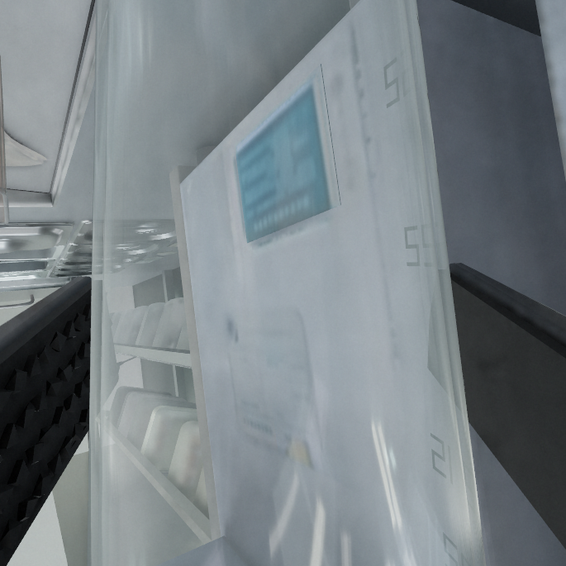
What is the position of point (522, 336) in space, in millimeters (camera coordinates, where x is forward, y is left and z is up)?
(61, -35, -8)

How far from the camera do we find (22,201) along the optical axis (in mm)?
431

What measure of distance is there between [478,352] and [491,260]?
0.319ft

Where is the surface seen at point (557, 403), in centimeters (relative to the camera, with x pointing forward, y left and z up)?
(5.4, -3.5, -1.6)

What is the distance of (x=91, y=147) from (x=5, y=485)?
0.309 metres

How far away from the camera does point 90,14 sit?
0.618 ft

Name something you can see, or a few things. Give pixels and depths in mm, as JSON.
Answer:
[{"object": "pan lid", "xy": [19, 235], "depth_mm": 507}]

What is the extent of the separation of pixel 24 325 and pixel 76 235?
1.998 ft

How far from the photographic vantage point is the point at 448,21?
0.520 feet

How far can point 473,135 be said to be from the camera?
159mm

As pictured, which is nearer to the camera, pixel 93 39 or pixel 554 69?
pixel 554 69

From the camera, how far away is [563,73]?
115 millimetres

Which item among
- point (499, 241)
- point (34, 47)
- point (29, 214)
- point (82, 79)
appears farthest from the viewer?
point (29, 214)

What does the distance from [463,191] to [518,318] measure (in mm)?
102

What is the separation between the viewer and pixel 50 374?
0.211 ft

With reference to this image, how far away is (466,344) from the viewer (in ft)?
0.254

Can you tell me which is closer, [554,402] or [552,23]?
[554,402]

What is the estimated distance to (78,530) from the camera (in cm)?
71.6
